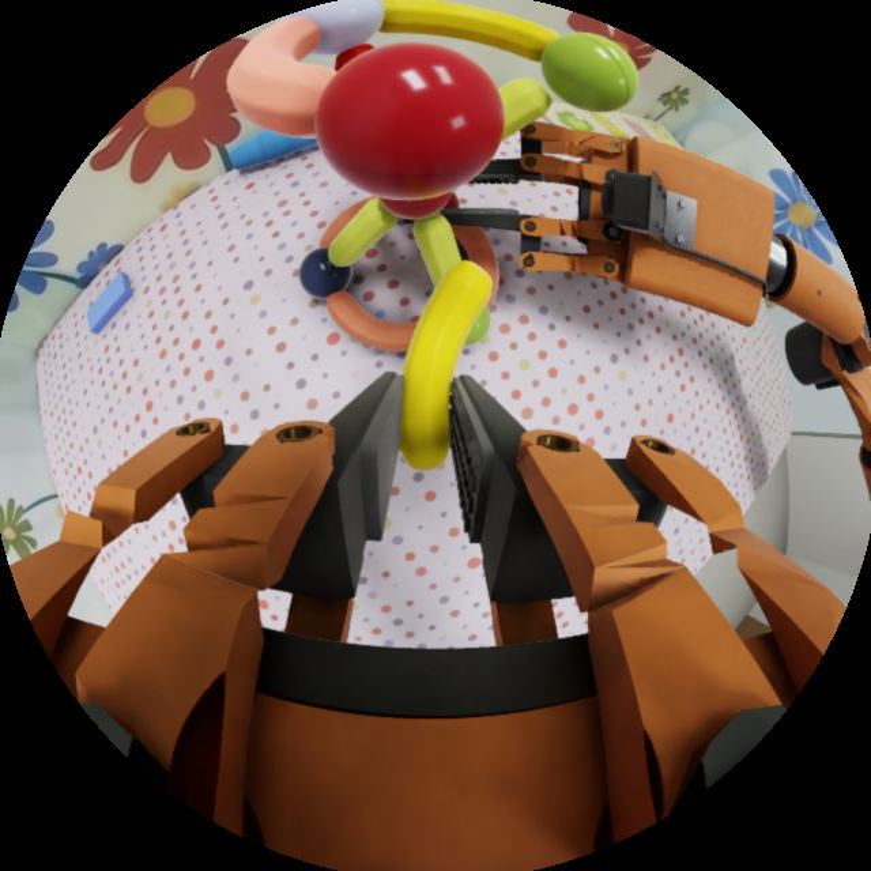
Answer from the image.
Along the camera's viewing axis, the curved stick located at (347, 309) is 17 cm out.
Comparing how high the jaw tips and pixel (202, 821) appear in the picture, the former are higher.
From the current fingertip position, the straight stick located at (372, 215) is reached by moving 3 cm left, 8 cm up and 4 cm forward.
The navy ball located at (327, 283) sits 11 cm from the gripper's fingertips.
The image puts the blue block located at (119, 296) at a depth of 15 cm.
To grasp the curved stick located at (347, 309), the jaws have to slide left.
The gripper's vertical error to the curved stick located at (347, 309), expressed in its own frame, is 4 cm up.
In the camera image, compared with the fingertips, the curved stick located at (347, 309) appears higher.
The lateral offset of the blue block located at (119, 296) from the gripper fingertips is 28 cm left.
